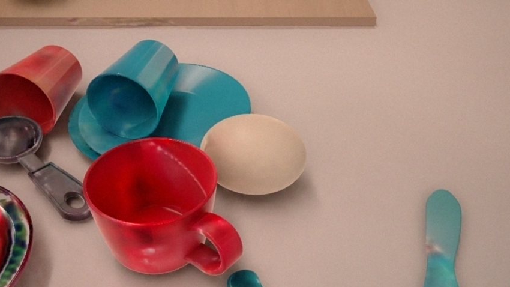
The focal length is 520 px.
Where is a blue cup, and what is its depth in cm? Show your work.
Location: (138, 95)
Edge pixels: (99, 124), (177, 60)
Size in the image = √((177 − 99)² + (124 − 60)²) = 101 px
Actual size ≈ 6.1 cm
Distance = focal length × actual size / size in the image = 520 × 6.1 / 101 = 31.4 cm
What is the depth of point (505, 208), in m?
0.273
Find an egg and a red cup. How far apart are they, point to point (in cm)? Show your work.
Egg: at (259, 148), depth ≈ 24.9 cm
Red cup: at (35, 97), depth ≈ 33.5 cm
Gap across the image ≈ 14.8 cm
Depth gap = 33.5 − 24.9 = 8.6 cm
Straight-line distance = √(gap across the image² + depth gap²) = √(14.8² + 8.6²) = 17.1 cm
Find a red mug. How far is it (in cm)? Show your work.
Location: (134, 193)
Edge pixels: (135, 139), (180, 268)
Size in the image = √((180 − 135)² + (268 − 139)²) = 137 px
Actual size ≈ 6.4 cm
Distance = focal length × actual size / size in the image = 520 × 6.4 / 137 = 24.3 cm
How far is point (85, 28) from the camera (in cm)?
42.0
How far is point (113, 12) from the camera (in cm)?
42.5
